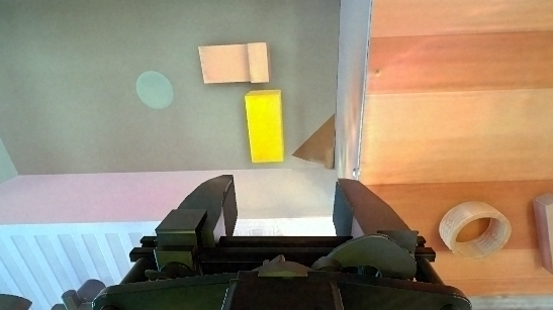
Estimate how far the spot at pixel 461,279 sits to the left or right of the gripper tips. [centimetres] Leave out the unit. Count right as positive. Answer: +14.2
Estimate how far the wooden ring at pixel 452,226 sits to the left or right of the gripper tips. [centimetres] Leave out the unit. Positive means right. Answer: +11.2
Estimate how far the yellow block located at 271,121 sits to the left or right of the gripper tips. [centimetres] Leave out the unit. Count right as positive. Answer: -1.4
Estimate how far the plain wooden block located at 227,64 sits to the left or right of the gripper tips. [centimetres] Leave out the unit. Positive means right. Answer: -5.0
Estimate how far the spot at pixel 264,129 sits to the left or right of the gripper tips. [centimetres] Leave out the unit. Positive means right. Answer: -2.0
To point my fingers straight at the yellow block located at 271,121, up or down in my image? Answer: up
Is the wooden ring beyond where the jaws end up after a 6 cm advance along their pointing direction? Reply YES or NO. Answer: NO
